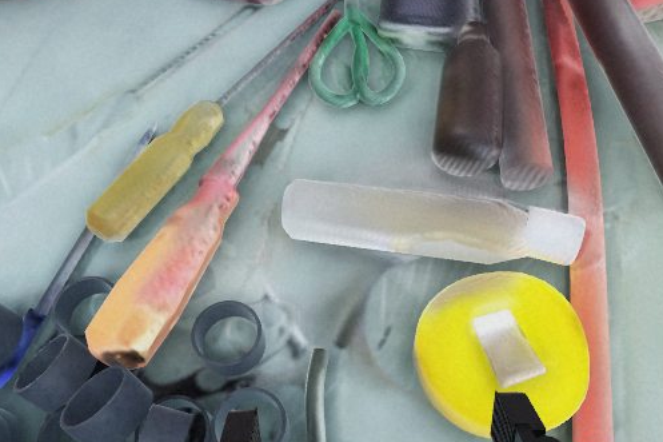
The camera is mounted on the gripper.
Q: Edge to edge, how wide is the dark grey ring near 235,366? Spell it out.
A: three centimetres
Q: From where this photo was taken, how far away is the orange screwdriver near 139,334? Spell it out.
A: twenty-one centimetres
Q: Can I get the width of the translucent little bottle near 364,211? Spell it out.
A: three centimetres
Q: What is the distance between the camera and the yellow tape measure near 456,374? Spell it out.
A: twenty-one centimetres
Q: please estimate depth for the dark grey ring near 235,366
Spell it out.
A: twenty-three centimetres
Q: How long do you think the translucent little bottle near 364,211 is? Spell it out.
A: eleven centimetres
